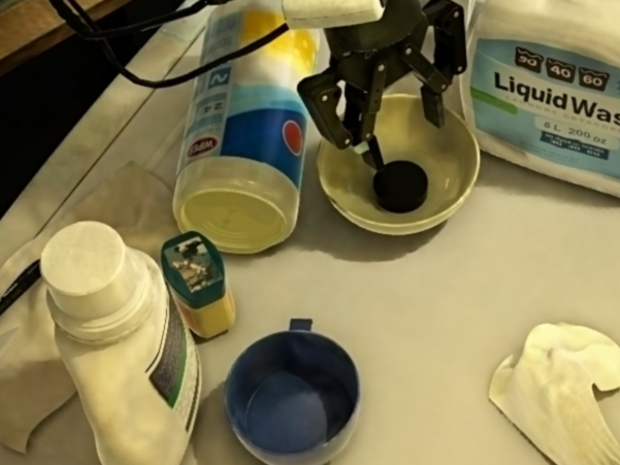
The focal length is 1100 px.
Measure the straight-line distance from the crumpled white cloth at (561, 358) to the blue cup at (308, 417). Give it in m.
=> Around 0.205 m.
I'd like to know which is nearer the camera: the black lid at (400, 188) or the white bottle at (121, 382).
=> The white bottle.
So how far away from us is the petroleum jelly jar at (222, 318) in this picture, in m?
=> Around 0.914 m.
